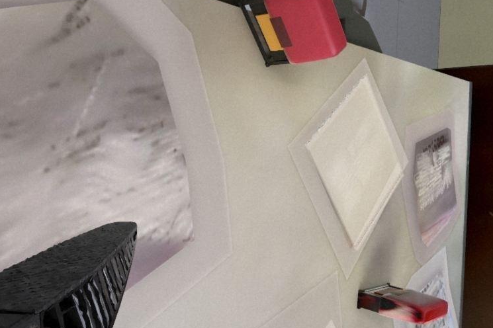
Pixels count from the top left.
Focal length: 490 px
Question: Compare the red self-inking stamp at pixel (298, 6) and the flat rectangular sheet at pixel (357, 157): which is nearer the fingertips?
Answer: The red self-inking stamp sits closer.

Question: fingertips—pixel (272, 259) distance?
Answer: Pixel (272, 259) is 350 millimeters away.

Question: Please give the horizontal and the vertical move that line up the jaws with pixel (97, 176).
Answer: The move is 102 millimeters left and 58 millimeters down.

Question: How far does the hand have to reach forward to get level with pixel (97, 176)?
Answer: Something like 142 millimeters.

